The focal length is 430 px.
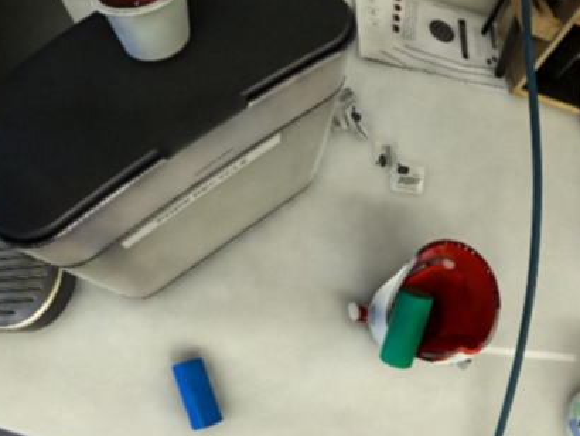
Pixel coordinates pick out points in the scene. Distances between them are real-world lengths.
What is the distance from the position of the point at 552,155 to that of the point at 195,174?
0.46 meters

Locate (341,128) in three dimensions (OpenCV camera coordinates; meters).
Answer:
(0.057, -0.097, 0.455)

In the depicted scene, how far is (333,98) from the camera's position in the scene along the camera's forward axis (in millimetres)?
280

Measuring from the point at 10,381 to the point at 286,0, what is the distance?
1.385 feet

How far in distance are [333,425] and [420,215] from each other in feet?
0.74

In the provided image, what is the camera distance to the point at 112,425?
1.131 ft

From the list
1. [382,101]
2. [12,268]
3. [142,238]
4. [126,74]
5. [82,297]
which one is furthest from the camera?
[382,101]

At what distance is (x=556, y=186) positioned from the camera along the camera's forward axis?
0.47 metres

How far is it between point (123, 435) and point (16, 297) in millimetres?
168

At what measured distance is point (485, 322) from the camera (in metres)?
0.31

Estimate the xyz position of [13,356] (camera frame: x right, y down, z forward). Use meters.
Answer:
(-0.280, 0.135, 0.355)

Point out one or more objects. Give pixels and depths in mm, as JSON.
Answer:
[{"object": "printed paper sheet", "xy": [451, 36], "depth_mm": 515}, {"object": "small white container", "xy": [160, 30], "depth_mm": 191}, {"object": "blue cable", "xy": [534, 91], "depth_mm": 316}, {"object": "lidded container", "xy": [241, 128], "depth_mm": 228}]

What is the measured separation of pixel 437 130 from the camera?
46.8 centimetres

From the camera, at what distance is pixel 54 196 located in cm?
18.7

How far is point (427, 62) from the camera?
19.56 inches

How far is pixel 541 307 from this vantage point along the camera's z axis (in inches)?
16.39

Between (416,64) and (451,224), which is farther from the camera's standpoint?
(416,64)

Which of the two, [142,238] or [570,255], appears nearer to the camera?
[142,238]
